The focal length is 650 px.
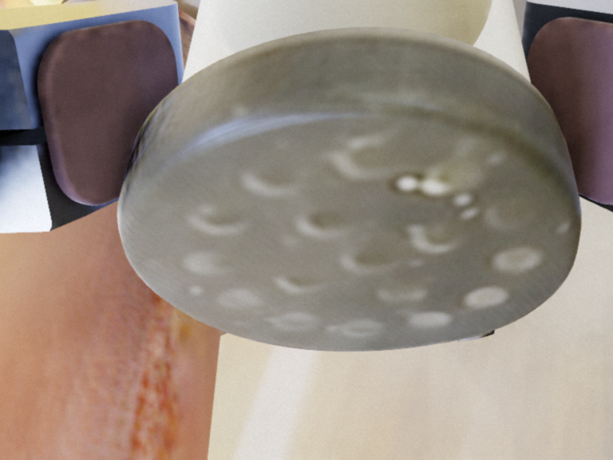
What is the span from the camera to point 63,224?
0.373 ft

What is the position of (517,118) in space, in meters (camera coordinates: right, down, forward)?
(0.028, -0.015, 0.086)

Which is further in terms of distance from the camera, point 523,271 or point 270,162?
point 523,271

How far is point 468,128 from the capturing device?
8.3cm

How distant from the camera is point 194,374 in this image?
16.6 centimetres

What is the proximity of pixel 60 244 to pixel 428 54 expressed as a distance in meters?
0.109

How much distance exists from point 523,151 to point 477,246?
0.068 ft

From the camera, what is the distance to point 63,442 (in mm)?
136

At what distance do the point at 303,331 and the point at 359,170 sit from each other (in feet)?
0.168

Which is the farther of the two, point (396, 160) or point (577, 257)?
point (577, 257)

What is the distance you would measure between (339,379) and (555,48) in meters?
0.163

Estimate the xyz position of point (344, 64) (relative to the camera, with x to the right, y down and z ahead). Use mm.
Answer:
(5, -21, 82)

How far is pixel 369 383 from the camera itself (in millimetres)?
233

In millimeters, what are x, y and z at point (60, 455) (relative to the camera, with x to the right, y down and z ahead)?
(-50, 46, 135)

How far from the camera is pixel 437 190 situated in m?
0.092

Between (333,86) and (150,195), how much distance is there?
3.2cm

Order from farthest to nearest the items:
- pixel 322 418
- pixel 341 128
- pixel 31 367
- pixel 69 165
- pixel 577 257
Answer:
1. pixel 322 418
2. pixel 577 257
3. pixel 31 367
4. pixel 69 165
5. pixel 341 128

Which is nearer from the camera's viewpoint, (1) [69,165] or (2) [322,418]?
(1) [69,165]

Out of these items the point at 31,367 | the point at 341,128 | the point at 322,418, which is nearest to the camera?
the point at 341,128

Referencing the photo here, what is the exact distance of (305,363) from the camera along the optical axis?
0.274 m

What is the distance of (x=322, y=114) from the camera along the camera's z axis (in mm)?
81

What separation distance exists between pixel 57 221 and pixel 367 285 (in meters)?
0.054

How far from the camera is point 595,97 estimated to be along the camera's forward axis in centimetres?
11.0
